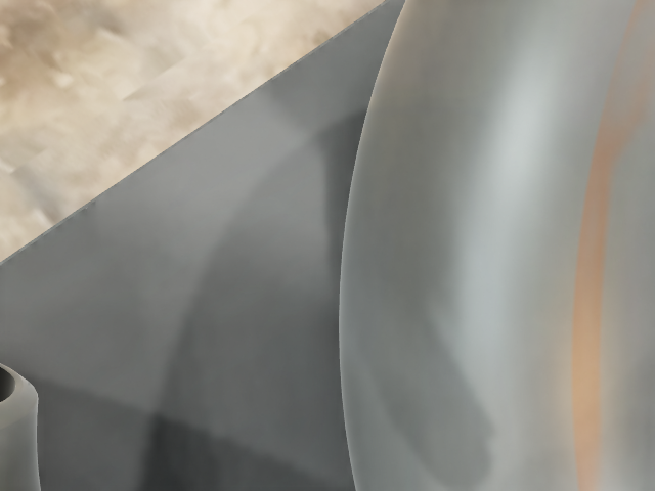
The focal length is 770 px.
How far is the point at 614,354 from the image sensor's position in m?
0.14

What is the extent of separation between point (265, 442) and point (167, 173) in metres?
0.09

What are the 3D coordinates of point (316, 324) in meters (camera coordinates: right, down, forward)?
(-0.003, 0.024, 0.234)

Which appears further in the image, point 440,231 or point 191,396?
point 191,396

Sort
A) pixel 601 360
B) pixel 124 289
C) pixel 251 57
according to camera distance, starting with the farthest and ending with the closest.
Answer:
pixel 251 57
pixel 124 289
pixel 601 360

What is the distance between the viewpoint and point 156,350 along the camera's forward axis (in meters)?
0.22

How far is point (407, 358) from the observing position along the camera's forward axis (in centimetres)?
15.7

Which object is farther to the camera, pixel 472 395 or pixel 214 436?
pixel 214 436

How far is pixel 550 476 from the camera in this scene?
141mm

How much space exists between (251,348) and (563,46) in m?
0.13

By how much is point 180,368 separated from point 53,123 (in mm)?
1237

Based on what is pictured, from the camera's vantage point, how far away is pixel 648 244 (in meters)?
0.14

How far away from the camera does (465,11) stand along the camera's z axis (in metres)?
0.16

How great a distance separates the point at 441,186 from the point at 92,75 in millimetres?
1324

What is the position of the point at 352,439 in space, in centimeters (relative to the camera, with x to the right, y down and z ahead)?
(0.6, 4.6, 18.1)

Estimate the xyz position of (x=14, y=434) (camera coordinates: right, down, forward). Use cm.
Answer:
(-5.9, 3.6, 14.5)

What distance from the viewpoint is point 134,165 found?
4.561 ft

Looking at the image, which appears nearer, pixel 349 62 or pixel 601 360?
pixel 601 360

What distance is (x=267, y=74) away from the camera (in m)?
1.45

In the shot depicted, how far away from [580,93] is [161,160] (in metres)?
0.12

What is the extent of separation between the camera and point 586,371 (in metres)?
0.14

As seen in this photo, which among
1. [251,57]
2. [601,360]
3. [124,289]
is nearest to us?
[601,360]

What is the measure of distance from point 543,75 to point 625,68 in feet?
0.05
